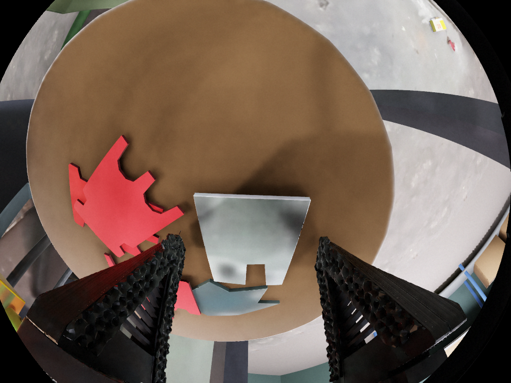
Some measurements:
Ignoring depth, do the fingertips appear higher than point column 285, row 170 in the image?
No.
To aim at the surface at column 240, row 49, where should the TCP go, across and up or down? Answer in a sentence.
You'd go 0.003 m to the left and 0.093 m up.
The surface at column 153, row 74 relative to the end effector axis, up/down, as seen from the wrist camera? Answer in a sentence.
You need 0.087 m up.
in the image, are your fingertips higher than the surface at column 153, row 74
No.
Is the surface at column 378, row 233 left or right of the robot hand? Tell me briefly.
Easy: right.
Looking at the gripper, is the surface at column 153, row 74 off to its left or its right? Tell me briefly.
Left for the surface at column 153, row 74.
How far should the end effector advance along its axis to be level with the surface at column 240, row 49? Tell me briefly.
0.008 m along the approach axis.
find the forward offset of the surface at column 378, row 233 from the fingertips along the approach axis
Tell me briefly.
0.007 m more.
